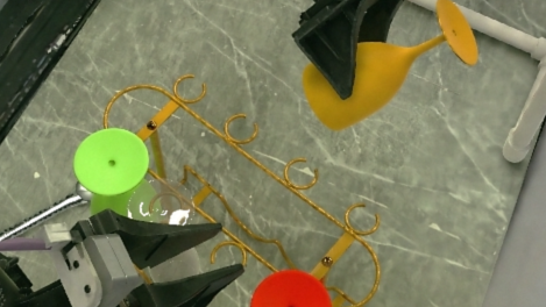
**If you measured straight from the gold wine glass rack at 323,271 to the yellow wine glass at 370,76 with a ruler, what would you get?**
about 0.21 meters

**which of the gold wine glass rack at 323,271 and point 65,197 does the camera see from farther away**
point 65,197

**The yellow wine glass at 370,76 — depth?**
about 0.89 meters

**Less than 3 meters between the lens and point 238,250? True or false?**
true

